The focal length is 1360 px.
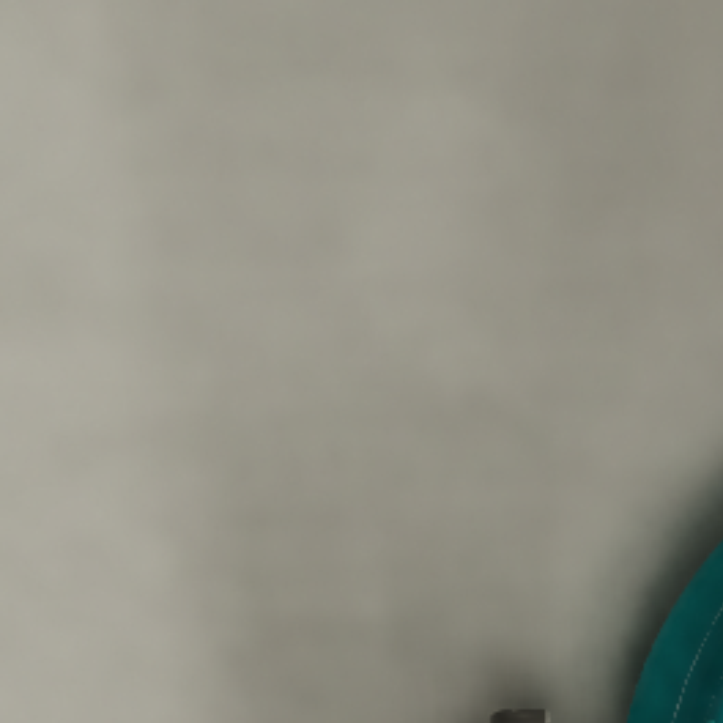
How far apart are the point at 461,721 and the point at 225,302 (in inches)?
2.23

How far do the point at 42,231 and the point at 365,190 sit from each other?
0.108ft

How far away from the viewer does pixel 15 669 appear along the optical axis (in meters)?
0.147

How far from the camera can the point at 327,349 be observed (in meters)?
0.148

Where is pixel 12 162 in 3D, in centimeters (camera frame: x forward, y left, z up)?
(13.9, 3.4, 1.9)

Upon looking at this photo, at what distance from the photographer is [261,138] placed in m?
0.144

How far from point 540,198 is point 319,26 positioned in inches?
1.17

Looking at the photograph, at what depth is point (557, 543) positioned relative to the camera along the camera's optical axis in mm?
157

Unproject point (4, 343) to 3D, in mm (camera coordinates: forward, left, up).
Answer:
(142, 36, 1)

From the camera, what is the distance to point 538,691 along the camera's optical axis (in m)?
0.160

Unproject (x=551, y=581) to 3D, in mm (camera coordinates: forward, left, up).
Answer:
(158, -22, -26)

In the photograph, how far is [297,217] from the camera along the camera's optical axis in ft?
0.478

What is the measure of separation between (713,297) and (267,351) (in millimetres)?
52

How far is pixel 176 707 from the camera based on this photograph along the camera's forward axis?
0.495 feet

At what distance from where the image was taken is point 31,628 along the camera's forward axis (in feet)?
0.481

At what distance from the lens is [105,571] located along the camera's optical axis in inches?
5.79
